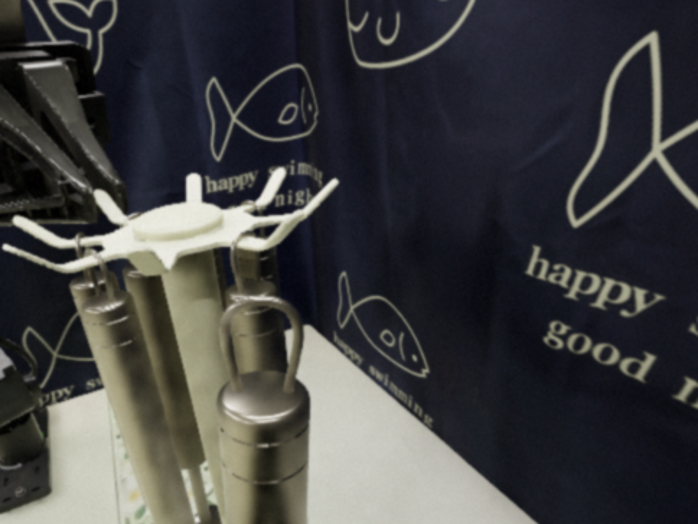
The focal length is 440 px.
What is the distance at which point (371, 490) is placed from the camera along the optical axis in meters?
0.516

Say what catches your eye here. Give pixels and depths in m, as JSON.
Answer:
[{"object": "white utensil rack", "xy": [176, 237], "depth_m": 0.122}, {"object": "steel kitchen utensil", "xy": [264, 504], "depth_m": 0.064}, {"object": "hanging kitchen utensil", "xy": [149, 428], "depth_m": 0.126}]

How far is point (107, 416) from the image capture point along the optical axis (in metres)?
0.616

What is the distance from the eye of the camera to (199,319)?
0.139 metres

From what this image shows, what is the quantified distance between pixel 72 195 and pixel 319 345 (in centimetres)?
70.2

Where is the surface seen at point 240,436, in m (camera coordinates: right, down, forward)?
(-0.017, 0.027, 0.061)

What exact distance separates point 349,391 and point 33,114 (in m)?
0.602

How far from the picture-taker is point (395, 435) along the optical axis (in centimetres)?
60.9

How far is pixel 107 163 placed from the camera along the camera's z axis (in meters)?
0.162

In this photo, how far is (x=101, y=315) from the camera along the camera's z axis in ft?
0.364

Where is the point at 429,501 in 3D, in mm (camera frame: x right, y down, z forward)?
(83, 291, 507)

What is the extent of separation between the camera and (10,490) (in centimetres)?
45.6

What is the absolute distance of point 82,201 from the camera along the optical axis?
0.151 m
